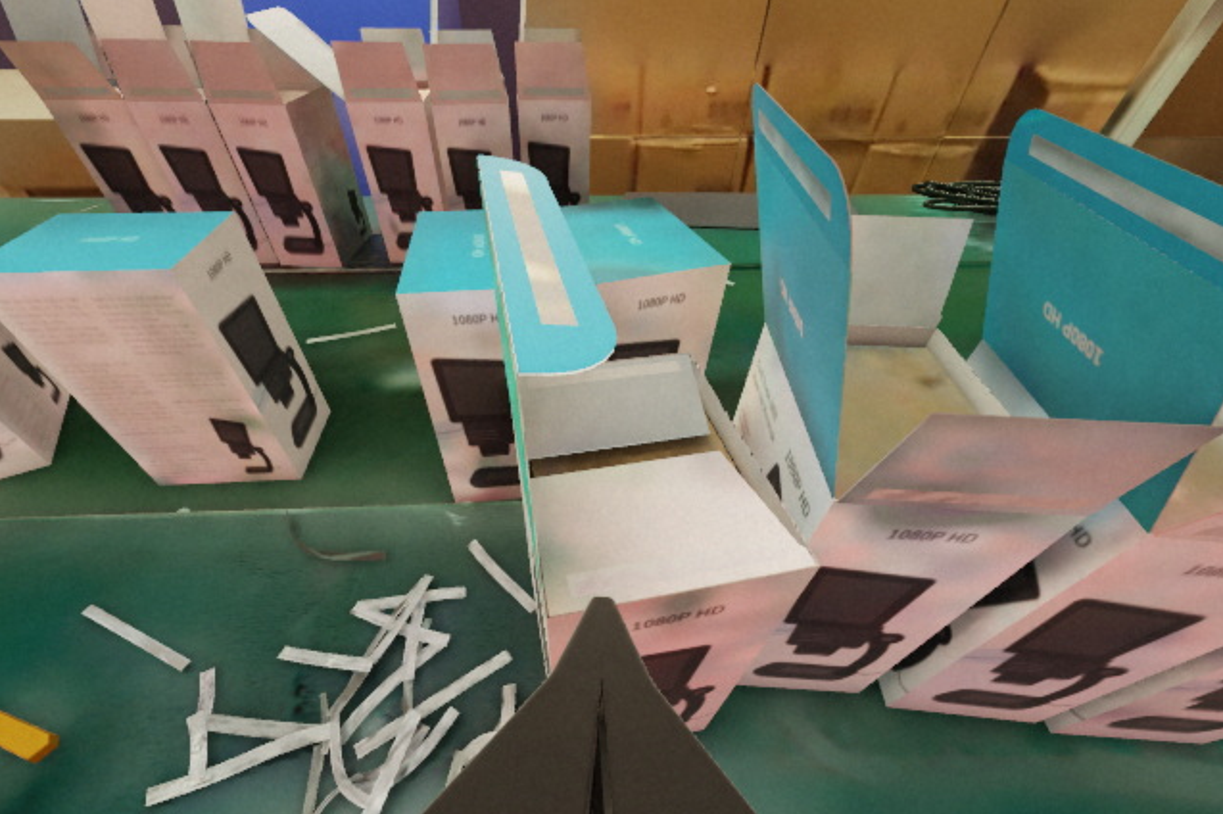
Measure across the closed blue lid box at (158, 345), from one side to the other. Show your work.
Real span: about 20.3 cm
Opposite edges: (90, 412), (254, 253)
Span in the image = sqrt((254 - 90)^2 + (412 - 253)^2) = 228 px
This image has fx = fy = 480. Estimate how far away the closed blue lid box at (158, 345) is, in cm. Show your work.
Depth = focal length * real span / span in the image = 480 * 20.3 / 228 = 42.7 cm
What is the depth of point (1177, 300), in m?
0.160
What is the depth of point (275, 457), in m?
0.493
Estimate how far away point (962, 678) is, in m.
0.320
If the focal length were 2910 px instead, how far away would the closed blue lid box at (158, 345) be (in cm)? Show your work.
Depth = focal length * real span / span in the image = 2910 * 20.3 / 228 = 259.1 cm
